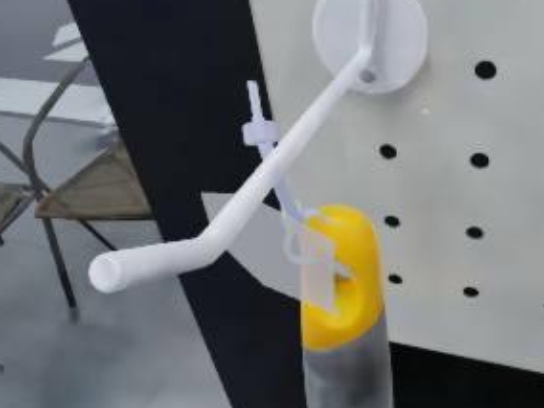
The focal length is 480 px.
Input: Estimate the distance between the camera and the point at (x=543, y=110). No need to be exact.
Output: 12 centimetres
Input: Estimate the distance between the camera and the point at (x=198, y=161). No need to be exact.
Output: 24 centimetres
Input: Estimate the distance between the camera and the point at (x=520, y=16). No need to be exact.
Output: 11 centimetres
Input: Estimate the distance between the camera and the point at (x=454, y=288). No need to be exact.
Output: 17 centimetres
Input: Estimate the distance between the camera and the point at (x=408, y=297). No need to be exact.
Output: 18 centimetres
